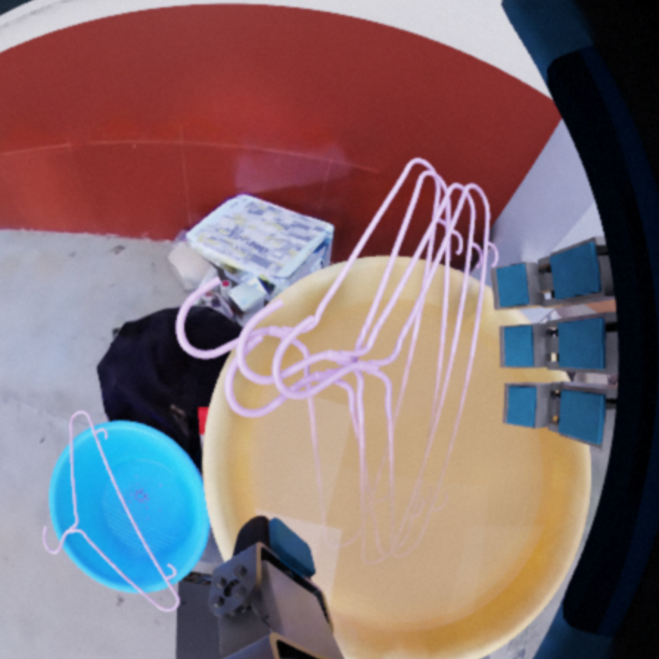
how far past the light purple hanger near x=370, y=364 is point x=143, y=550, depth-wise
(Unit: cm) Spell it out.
twenty-seven centimetres
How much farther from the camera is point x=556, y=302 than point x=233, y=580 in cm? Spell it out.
seven centimetres
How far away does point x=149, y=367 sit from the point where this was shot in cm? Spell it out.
sixty-nine centimetres
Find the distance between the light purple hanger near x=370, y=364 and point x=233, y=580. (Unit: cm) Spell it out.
twenty centimetres
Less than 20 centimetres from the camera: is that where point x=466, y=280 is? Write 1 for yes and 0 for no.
0
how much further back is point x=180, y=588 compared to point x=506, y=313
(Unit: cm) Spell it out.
nineteen centimetres
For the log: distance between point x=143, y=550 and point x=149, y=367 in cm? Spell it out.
forty-four centimetres
